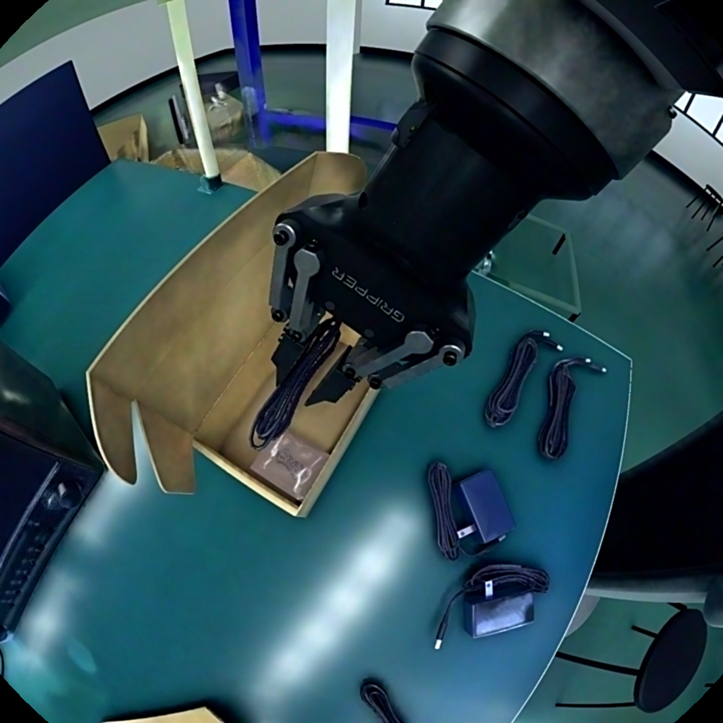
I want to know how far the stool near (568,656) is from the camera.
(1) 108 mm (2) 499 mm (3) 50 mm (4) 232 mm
(2) 499 mm
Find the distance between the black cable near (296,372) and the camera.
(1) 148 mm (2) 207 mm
(2) 207 mm
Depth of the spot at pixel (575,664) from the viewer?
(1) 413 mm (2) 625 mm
(2) 625 mm
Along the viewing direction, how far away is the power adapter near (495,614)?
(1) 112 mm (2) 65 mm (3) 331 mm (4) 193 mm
(4) 193 mm
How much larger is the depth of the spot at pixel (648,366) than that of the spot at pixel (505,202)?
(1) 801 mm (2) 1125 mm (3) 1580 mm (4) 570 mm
(2) 1125 mm
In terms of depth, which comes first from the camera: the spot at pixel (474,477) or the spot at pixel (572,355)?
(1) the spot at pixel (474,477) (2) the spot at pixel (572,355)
(1) the spot at pixel (474,477)
